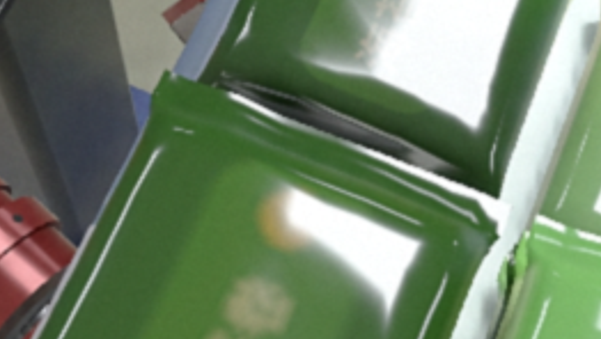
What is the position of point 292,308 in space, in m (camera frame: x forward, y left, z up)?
(0.266, 0.001, -0.026)

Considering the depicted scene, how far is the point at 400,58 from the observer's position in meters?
0.317

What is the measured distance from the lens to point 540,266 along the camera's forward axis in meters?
0.278

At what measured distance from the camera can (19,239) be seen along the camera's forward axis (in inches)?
21.16

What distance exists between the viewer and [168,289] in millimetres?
268

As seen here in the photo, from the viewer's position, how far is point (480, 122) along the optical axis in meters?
0.313

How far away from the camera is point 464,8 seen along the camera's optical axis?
32.2 cm

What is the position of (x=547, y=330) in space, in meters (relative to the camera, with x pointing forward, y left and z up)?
(0.268, -0.048, -0.032)

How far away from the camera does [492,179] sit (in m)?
0.313

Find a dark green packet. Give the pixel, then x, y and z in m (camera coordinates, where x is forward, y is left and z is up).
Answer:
(177, 273), at (0.269, 0.023, -0.020)

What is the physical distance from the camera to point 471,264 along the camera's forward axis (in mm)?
278

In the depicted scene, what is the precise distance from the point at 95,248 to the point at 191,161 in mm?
25
